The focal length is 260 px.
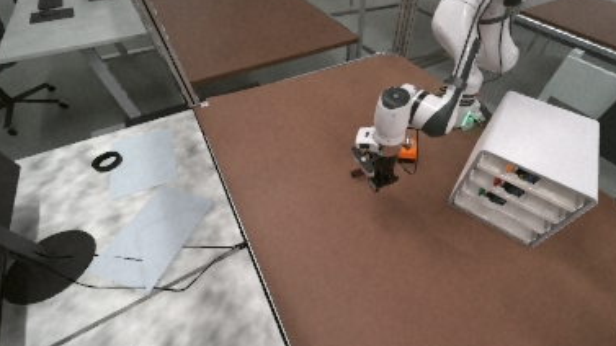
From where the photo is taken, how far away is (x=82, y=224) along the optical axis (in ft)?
3.169

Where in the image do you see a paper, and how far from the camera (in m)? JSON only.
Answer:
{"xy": [156, 237], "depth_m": 0.901}

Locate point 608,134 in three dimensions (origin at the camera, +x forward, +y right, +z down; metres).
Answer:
(0.958, 1.386, -0.172)

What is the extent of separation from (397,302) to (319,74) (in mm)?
1154

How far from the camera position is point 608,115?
36.52 inches

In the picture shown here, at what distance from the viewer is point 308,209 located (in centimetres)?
90.6

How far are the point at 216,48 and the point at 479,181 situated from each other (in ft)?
5.291

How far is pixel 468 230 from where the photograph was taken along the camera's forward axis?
797 millimetres

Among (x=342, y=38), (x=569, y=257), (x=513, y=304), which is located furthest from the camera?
(x=342, y=38)

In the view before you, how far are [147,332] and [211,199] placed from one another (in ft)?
1.232

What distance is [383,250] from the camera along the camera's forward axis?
0.795 metres

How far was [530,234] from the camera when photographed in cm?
73.3

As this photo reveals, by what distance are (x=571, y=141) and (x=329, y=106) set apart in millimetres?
913

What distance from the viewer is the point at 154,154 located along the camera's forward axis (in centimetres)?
112.6

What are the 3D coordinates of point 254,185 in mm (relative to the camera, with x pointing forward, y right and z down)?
(988, -175, 37)

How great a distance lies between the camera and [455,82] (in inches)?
21.64

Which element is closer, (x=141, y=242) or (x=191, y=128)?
(x=141, y=242)

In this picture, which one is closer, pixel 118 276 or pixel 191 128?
pixel 118 276
